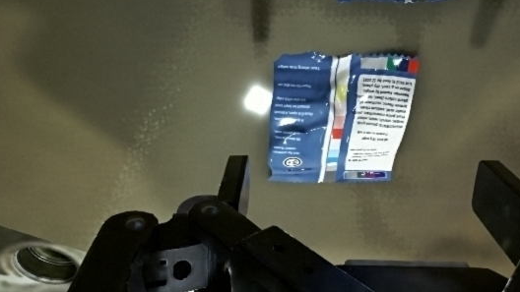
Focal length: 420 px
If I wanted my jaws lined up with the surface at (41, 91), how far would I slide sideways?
Left by 14.9 cm
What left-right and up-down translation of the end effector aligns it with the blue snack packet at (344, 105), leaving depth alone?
Left by 0.1 cm, then up by 1.5 cm
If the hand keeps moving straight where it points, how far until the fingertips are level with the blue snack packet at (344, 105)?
3.4 cm
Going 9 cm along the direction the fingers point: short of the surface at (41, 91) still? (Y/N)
N
